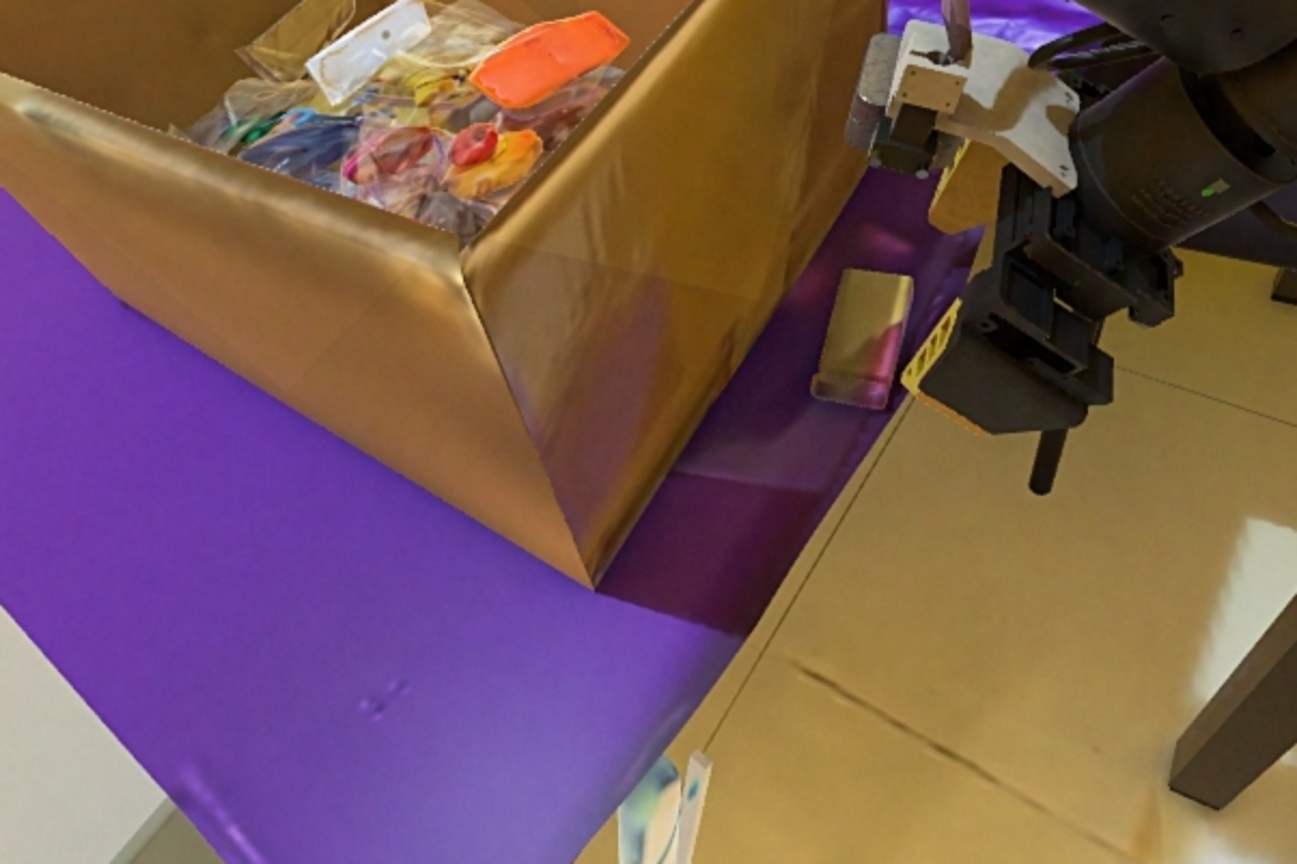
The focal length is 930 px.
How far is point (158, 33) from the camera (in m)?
0.555
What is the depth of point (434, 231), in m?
0.266
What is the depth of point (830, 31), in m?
0.413
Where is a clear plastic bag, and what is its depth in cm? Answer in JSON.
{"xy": [449, 44], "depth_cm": 53.8}
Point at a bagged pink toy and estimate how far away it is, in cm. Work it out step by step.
Position in the image: (395, 156)
Edge pixels: (351, 148), (450, 181)
Span in the image = sqrt((450 - 351)**2 + (181 - 148)**2) = 104 px
Physical span ~ 5.0 cm
Depth = focal length * physical span / span in the image = 930 * 5.0 / 104 = 44.7 cm
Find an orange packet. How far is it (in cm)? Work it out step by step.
Position in the image: (569, 67)
Edge pixels: (482, 91), (627, 36)
Span in the image = sqrt((627 - 482)**2 + (91 - 36)**2) = 155 px
Physical span ~ 8.6 cm
Depth = focal length * physical span / span in the image = 930 * 8.6 / 155 = 51.6 cm
